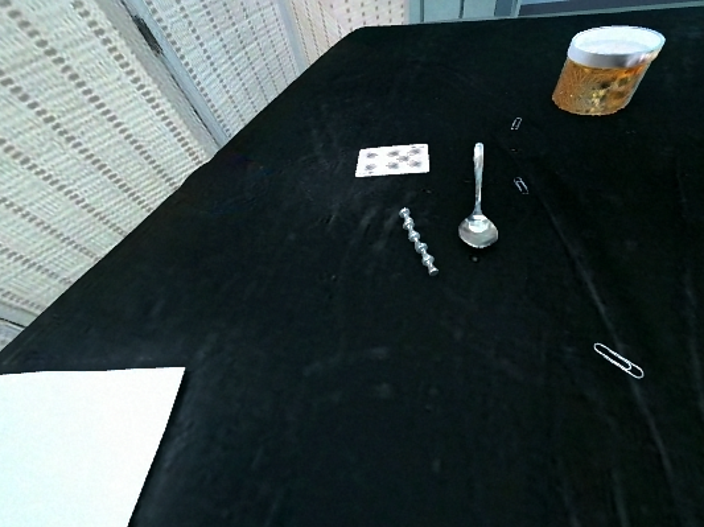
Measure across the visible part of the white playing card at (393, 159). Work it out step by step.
Real span ≈ 8.5 cm
Endpoints: (358, 162), (427, 157)
Span in the image = √((427 − 358)² + (162 − 157)²) = 69 px
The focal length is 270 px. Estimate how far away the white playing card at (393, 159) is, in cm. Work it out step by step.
Distance = focal length × real span ÷ span in the image = 270 × 8.5 ÷ 69 = 33.3 cm
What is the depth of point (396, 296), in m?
0.22
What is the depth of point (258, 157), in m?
0.38
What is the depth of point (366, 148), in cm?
35.4
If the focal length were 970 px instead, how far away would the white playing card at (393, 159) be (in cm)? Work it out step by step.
Distance = focal length × real span ÷ span in the image = 970 × 8.5 ÷ 69 = 119.5 cm
